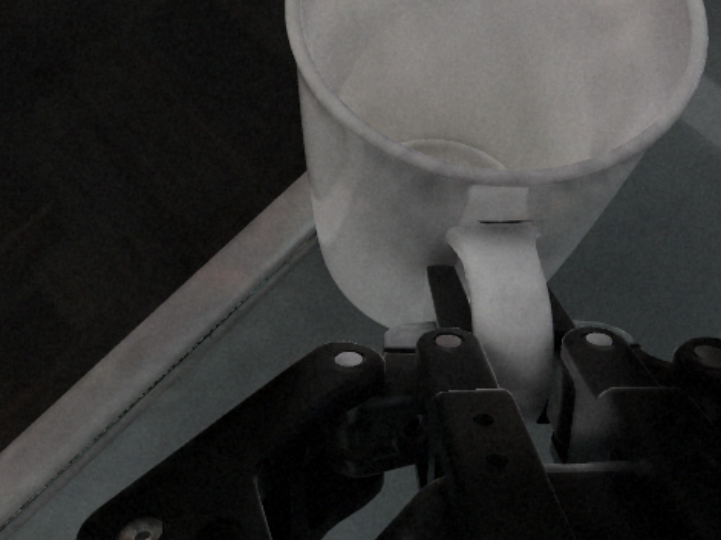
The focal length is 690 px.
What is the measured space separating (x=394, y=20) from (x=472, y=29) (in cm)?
2.6

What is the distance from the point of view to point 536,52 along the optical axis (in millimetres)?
203

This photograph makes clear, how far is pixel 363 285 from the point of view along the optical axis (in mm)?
203

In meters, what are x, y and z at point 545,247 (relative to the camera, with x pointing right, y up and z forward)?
(0.044, 0.006, 0.162)

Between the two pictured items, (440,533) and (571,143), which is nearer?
(440,533)

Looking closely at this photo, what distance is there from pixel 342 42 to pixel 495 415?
12.4 centimetres

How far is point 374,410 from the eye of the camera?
0.119m

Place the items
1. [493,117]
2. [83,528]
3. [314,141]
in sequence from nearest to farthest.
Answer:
1. [83,528]
2. [314,141]
3. [493,117]

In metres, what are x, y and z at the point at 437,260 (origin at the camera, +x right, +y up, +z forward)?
(0.018, 0.002, 0.165)

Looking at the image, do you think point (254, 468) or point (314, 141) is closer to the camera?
point (254, 468)

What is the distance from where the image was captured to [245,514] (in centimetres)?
8.6

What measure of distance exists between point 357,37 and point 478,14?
3.8 centimetres

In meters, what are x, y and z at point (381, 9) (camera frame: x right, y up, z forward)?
(0.006, 0.074, 0.190)

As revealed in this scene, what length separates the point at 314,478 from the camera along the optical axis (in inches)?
4.95

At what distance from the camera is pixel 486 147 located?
25.3cm

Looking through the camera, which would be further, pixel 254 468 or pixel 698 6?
pixel 698 6

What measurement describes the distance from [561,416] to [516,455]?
4.6 cm

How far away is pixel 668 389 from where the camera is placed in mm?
104

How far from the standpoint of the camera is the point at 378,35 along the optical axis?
200 mm

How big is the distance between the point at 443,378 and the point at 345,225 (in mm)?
70

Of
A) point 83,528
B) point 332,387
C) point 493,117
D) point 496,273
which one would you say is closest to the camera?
point 83,528

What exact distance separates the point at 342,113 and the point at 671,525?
0.087m

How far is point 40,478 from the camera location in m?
0.304
